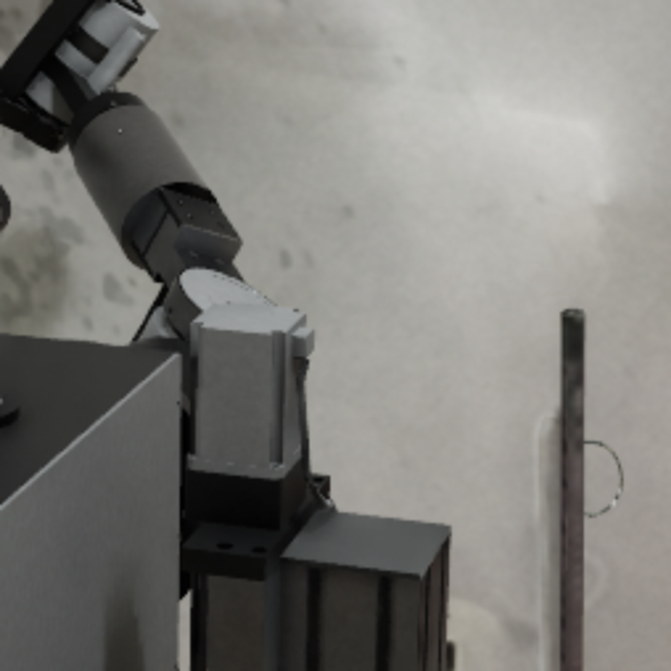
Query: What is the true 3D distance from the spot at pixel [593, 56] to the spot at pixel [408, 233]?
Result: 0.26 m
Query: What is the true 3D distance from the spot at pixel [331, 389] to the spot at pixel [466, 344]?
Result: 0.15 m
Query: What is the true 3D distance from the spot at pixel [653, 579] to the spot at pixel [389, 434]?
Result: 0.33 m
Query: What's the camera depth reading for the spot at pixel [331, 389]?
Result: 2.58 m
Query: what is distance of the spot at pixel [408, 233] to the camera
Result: 2.54 m
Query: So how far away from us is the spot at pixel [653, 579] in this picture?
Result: 2.64 m
